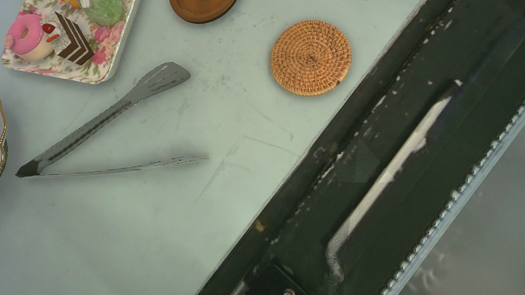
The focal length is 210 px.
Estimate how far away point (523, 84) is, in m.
0.220
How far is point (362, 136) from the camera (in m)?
0.239
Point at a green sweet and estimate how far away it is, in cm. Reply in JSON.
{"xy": [103, 10], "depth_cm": 30.7}
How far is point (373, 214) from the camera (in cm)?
22.5
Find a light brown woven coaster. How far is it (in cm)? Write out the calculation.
Pixel: (327, 55)
Opposite edges: (282, 87), (339, 29)
Apparent size = √((339 - 282)² + (87 - 29)²) = 81 px
Actual size ≈ 10.0 cm
Depth = focal length × actual size / apparent size = 210 × 10.0 / 81 = 25.9 cm
